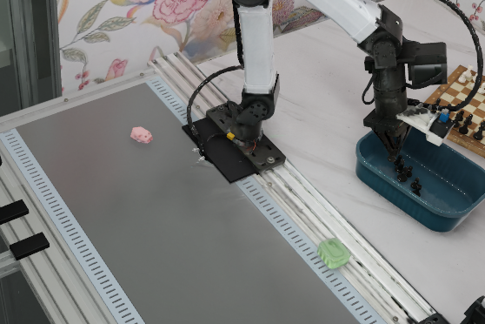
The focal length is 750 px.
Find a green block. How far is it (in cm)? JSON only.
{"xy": [340, 257], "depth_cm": 131.5}
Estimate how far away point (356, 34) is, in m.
1.275
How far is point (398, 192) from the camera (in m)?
1.404
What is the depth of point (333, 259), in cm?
131.2
